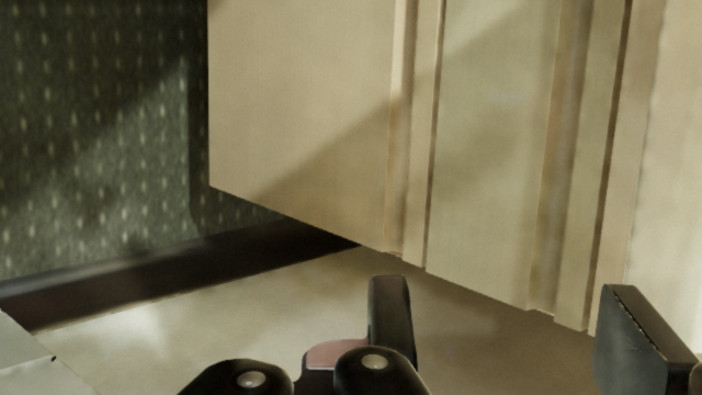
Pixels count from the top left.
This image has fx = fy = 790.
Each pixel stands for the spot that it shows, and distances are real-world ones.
[request] How far is pixel column 195, row 161 from pixel column 295, row 221?
[reply] About 6.7 inches
[request] How far off is pixel column 692, row 139 from whoever took this picture?
[reply] About 7.1 inches
[request] What depth would a depth sensor at the camera report for pixel column 523, row 326?
[reply] About 30.3 inches
[request] Pixel column 57, row 294 vs pixel column 295, row 221: is the first one nearer the camera? Answer yes or no.
[reply] Yes
